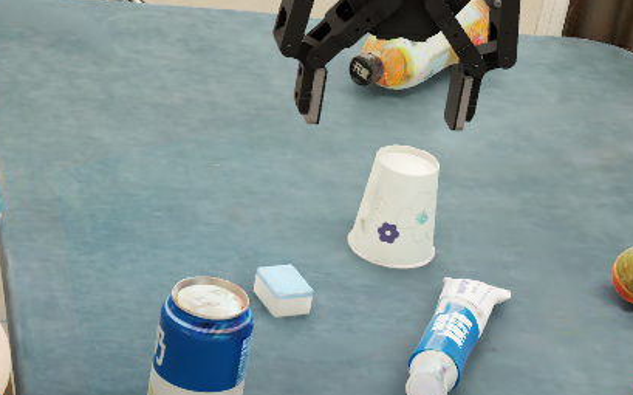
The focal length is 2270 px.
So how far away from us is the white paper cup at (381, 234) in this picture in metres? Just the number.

1.88

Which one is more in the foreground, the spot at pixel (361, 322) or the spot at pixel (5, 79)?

spot at pixel (361, 322)

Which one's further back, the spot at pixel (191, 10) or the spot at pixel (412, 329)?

spot at pixel (191, 10)

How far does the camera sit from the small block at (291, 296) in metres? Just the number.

1.78

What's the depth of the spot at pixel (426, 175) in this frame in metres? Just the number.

1.86

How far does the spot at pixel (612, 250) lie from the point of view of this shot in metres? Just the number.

1.98

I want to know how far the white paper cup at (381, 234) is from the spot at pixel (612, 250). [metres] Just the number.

0.23

